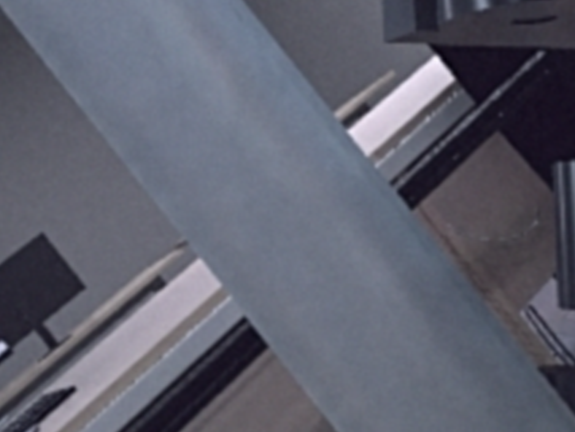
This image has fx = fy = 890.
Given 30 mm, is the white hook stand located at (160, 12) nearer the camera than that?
no
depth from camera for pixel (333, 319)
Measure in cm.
7.9 cm
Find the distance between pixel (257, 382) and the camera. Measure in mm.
1470 mm
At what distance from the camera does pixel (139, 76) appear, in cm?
7.6 cm
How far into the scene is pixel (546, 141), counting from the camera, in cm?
154.2 cm
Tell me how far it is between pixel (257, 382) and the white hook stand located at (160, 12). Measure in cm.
142.3 cm
